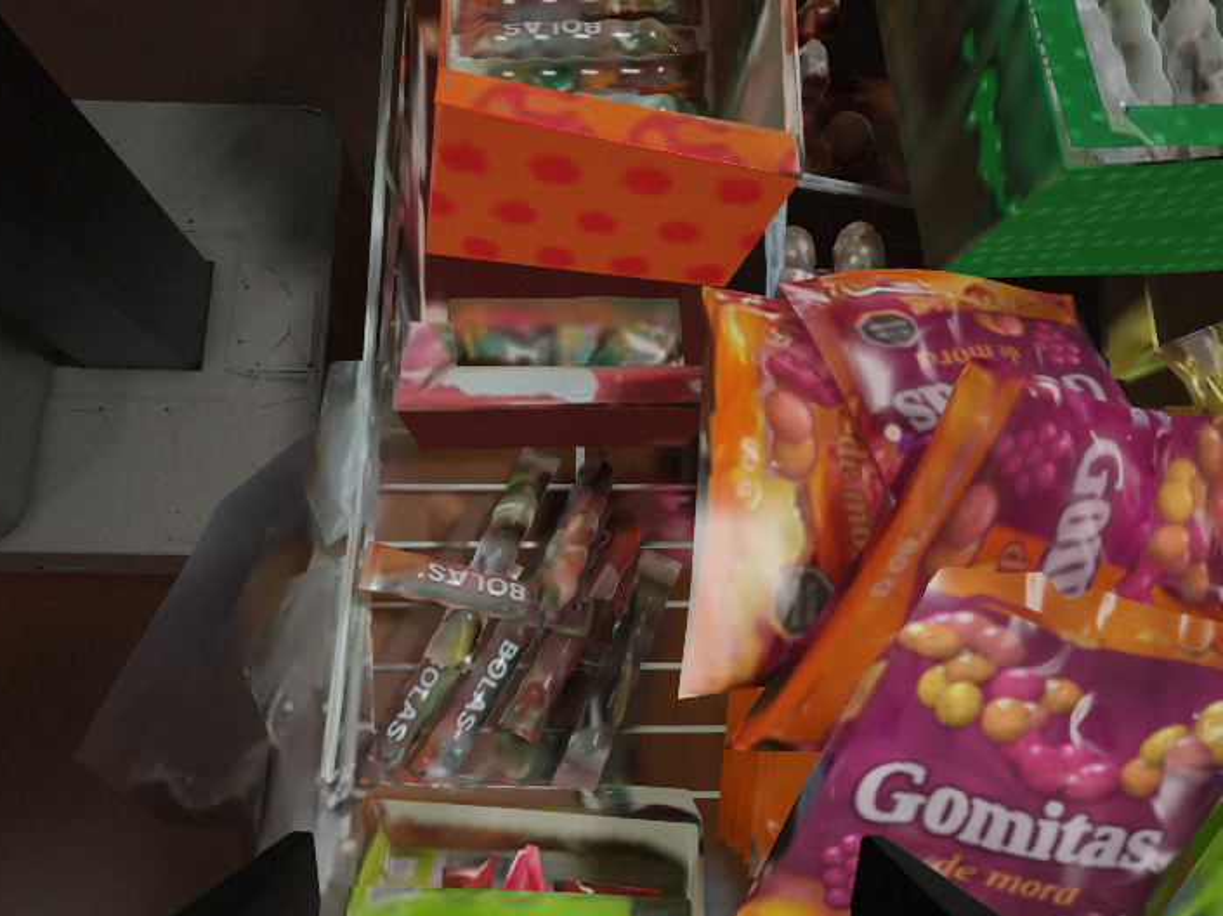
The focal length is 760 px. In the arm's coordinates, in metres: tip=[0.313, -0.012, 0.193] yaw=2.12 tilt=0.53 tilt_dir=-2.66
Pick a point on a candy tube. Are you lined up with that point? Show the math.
Candy tube: pixel (389, 753)
Going straight down, the gripper lands at: (555, 730)
Offset right in the image ≈ -0.066 m
Offset up in the image ≈ -0.009 m
Image right, in the arm's axes = (cos(yaw), sin(yaw)) = (cos(2.12), sin(2.12)) = (-0.522, 0.853)
Image up, in the arm's axes = (-sin(yaw), cos(yaw)) = (-0.853, -0.522)
Move = offset right · image right + offset up · image up = -0.066 · (-0.522, 0.853) + (-0.009) · (-0.853, -0.522) = (0.042, -0.052) m
New position = tip + move = (0.313, -0.012) + (0.042, -0.052) = (0.355, -0.064) m
Length of the move = √(0.042² + (-0.052)²) = 0.067 m
Lined up (within 0.02 m)? 0.067 ≥ 0.02, so no
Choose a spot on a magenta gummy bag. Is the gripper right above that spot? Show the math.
Magenta gummy bag: pixel (996, 493)
Going straight down, the gripper lands at: (555, 730)
Offset right in the image ≈ 0.106 m
Offset up in the image ≈ 0.071 m
Image right, in the arm's axes = (cos(yaw), sin(yaw)) = (cos(2.12), sin(2.12)) = (-0.522, 0.853)
Image up, in the arm's axes = (-sin(yaw), cos(yaw)) = (-0.853, -0.522)
Move = offset right · image right + offset up · image up = 0.106 · (-0.522, 0.853) + 0.071 · (-0.853, -0.522) = (-0.116, 0.053) m
New position = tip + move = (0.313, -0.012) + (-0.116, 0.053) = (0.197, 0.041) m
Length of the move = √((-0.116)² + 0.053²) = 0.128 m
Lined up (within 0.02 m)? 0.128 ≥ 0.02, so no
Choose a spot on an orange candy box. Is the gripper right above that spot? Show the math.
Orange candy box: pixel (510, 144)
Going straight down, the gripper lands at: (555, 730)
Offset right in the image ≈ -0.020 m
Offset up in the image ≈ 0.184 m
Image right, in the arm's axes = (cos(yaw), sin(yaw)) = (cos(2.12), sin(2.12)) = (-0.522, 0.853)
Image up, in the arm's axes = (-sin(yaw), cos(yaw)) = (-0.853, -0.522)
Move = offset right · image right + offset up · image up = -0.020 · (-0.522, 0.853) + 0.184 · (-0.853, -0.522) = (-0.147, -0.113) m
New position = tip + move = (0.313, -0.012) + (-0.147, -0.113) = (0.166, -0.125) m
Length of the move = √((-0.147)² + (-0.113)²) = 0.185 m
Lined up (within 0.02 m)? 0.185 ≥ 0.02, so no
